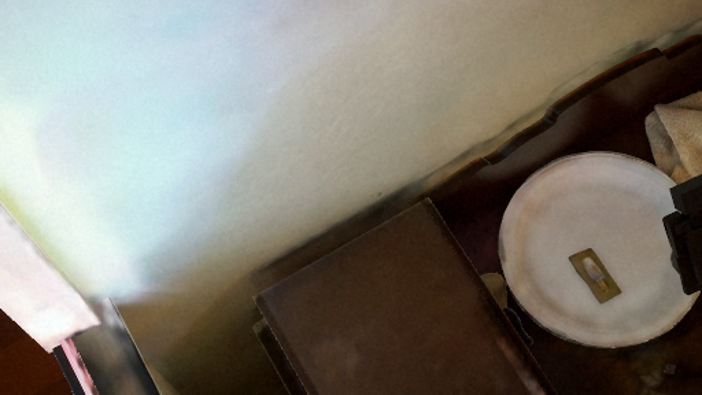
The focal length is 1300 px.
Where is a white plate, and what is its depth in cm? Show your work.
Pixel: (602, 199)
Opposite edges: (574, 156), (615, 345)
Apparent span = sqrt((615 - 574)^2 + (345 - 156)^2) = 193 px
Real span ≈ 25.1 cm
Distance = focal length * real span / apparent span = 1300 * 25.1 / 193 = 169.1 cm
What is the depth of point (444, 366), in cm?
150.4
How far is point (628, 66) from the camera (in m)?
1.59
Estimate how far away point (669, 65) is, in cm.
164.2
